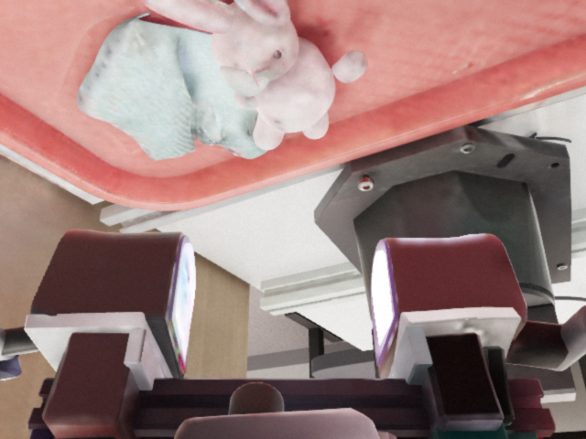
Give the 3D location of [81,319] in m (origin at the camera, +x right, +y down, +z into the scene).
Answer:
(-0.041, 0.020, 0.103)

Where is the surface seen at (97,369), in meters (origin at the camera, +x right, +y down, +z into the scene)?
(-0.036, 0.027, 0.097)

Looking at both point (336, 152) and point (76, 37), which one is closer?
point (76, 37)

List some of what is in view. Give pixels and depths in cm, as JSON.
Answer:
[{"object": "pink plush bunny", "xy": [300, 72], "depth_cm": 22.6}]

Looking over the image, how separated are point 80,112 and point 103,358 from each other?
0.216 m

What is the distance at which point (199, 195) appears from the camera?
334 mm

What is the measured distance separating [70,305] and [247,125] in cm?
18.8

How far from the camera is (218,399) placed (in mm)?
106

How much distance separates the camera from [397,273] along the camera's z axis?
0.388 feet

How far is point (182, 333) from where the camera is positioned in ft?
0.395

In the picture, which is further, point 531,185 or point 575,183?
point 575,183

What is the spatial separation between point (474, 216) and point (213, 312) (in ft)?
0.973

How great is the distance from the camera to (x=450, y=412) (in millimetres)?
93

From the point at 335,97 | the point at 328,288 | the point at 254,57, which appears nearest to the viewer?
the point at 254,57

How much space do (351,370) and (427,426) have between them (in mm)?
1972

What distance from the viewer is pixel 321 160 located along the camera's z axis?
29.9 cm

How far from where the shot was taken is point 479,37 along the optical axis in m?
0.240

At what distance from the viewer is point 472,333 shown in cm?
10.6
